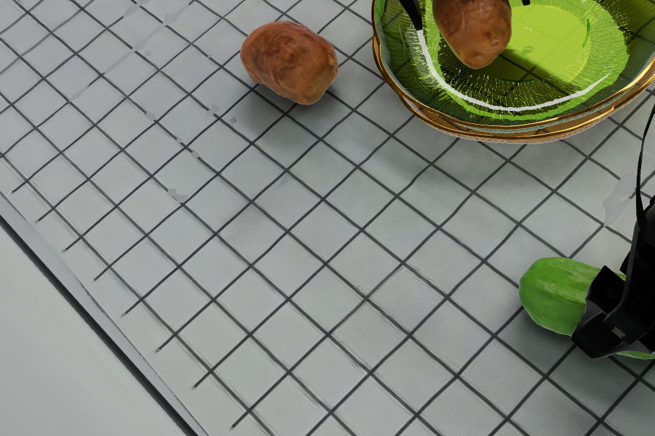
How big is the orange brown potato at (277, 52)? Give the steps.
Physical size ~ 8.4 cm
Endpoints: (246, 37), (333, 80)
Apparent size = sqrt((333 - 246)**2 + (80 - 37)**2) = 97 px
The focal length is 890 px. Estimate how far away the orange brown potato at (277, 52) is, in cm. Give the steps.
Distance from the camera = focal length * physical size / apparent size = 890 * 8.4 / 97 = 77.1 cm
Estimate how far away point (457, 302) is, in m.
0.646
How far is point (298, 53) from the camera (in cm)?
72.7
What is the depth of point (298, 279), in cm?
68.4
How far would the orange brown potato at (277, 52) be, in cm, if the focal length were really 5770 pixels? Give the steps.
Distance from the camera = focal length * physical size / apparent size = 5770 * 8.4 / 97 = 499.7 cm
